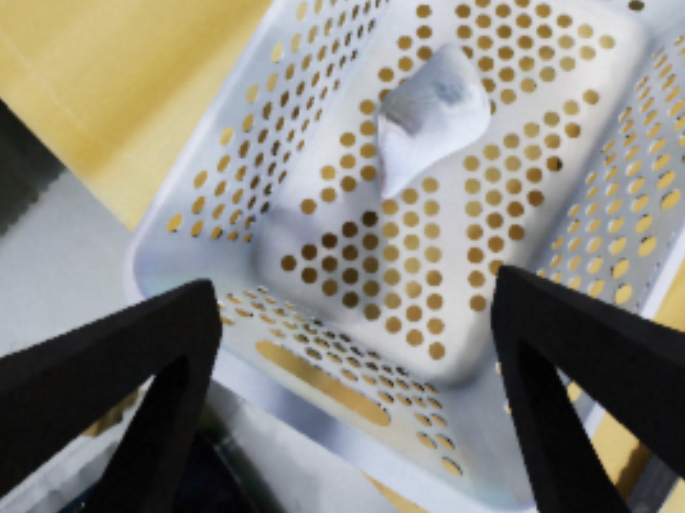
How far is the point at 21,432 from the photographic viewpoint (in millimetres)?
41

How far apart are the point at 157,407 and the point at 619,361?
0.067 m

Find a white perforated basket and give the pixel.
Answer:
(389, 455)

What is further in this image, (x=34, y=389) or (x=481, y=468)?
(x=481, y=468)

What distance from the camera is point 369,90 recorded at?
224 millimetres

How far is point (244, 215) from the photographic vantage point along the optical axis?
0.206 metres

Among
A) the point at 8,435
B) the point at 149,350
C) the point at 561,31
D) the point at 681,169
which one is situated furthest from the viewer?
the point at 561,31

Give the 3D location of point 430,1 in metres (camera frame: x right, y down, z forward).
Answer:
(0.056, -0.160, 0.219)

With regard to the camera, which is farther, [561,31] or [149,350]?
[561,31]

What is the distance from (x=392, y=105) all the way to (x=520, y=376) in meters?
0.167

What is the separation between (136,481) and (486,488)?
128 millimetres

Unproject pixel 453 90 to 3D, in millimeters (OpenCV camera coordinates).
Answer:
(56, -84, 178)

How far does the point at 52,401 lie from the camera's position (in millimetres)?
44

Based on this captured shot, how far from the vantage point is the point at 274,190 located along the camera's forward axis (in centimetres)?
22.0

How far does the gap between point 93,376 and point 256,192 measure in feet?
0.536

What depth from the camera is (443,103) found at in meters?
0.179

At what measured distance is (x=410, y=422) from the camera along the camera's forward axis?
0.165m

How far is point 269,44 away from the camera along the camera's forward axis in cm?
15.0
